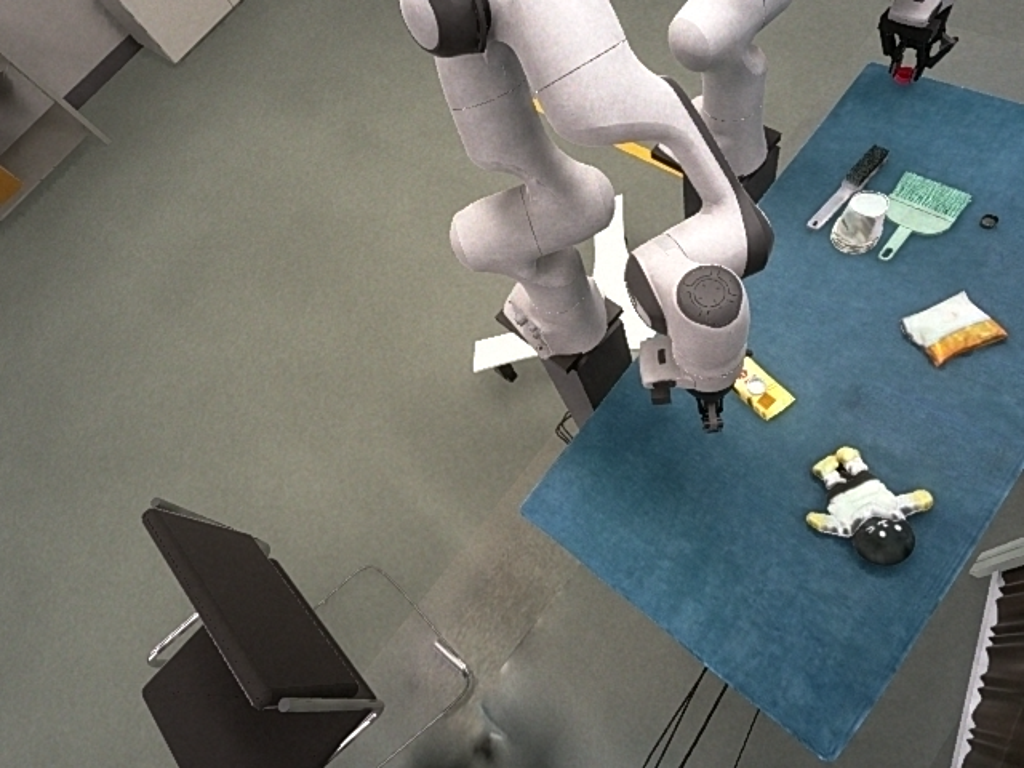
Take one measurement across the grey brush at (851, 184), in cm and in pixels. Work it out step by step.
Physical size ≈ 21.0 cm
Edge pixels: (811, 230), (884, 147)
Apparent size = √((884 − 811)² + (230 − 147)²) = 111 px
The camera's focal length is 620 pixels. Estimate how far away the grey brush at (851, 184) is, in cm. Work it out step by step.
Depth = focal length × physical size ÷ apparent size = 620 × 21.0 ÷ 111 = 117.3 cm
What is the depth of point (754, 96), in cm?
111.0
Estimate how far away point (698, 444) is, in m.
1.089
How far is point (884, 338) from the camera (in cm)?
107.2
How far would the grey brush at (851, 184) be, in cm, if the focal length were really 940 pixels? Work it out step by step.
Depth = focal length × physical size ÷ apparent size = 940 × 21.0 ÷ 111 = 177.8 cm
